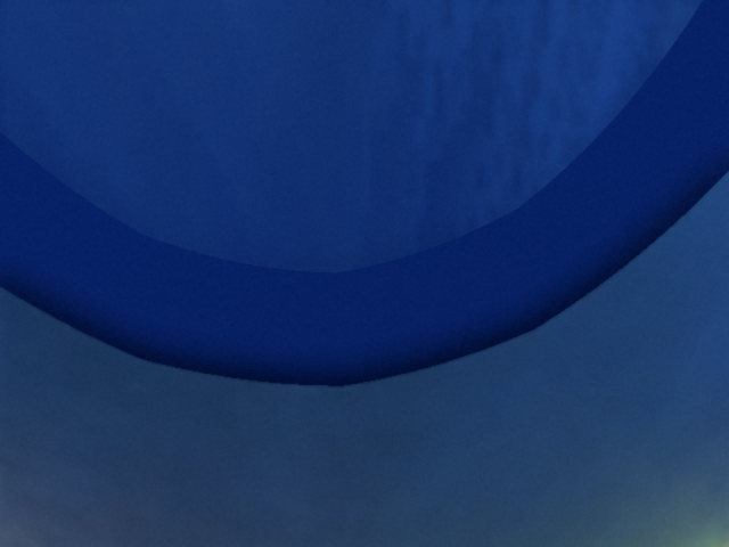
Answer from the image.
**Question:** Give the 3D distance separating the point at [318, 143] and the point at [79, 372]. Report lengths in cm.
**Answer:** 9.1 cm

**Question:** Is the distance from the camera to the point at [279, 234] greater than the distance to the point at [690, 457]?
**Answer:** Yes

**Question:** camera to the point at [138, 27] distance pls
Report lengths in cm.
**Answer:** 8.8 cm

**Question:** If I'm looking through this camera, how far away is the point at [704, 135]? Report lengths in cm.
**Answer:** 1.8 cm

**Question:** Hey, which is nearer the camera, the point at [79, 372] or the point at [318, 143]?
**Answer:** The point at [79, 372]

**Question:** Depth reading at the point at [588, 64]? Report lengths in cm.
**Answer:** 8.5 cm

